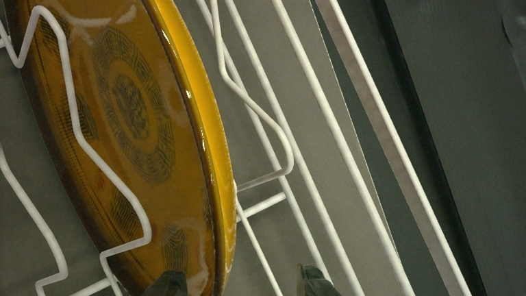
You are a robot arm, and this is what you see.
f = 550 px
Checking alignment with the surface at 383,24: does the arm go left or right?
right
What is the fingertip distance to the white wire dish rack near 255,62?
10.0 cm
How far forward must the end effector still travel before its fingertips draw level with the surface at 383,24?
17.6 cm
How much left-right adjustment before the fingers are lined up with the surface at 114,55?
4.0 cm to the left
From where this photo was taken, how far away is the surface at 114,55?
18.4 cm
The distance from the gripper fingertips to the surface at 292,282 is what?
13.6 cm
